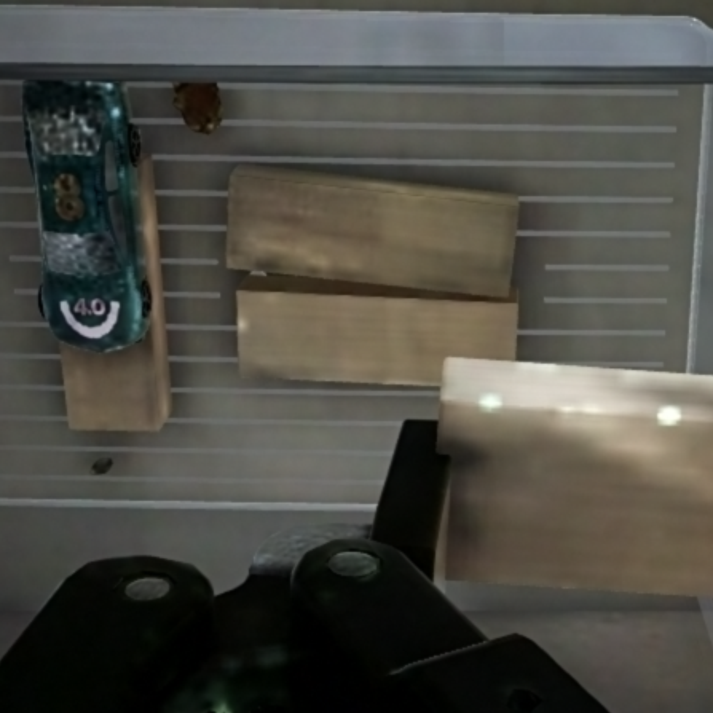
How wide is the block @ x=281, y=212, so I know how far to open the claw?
Side to side, the width of the block @ x=281, y=212 is about 0.028 m.
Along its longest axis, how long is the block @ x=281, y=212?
In the real world, the longest dimension of the block @ x=281, y=212 is about 0.075 m.
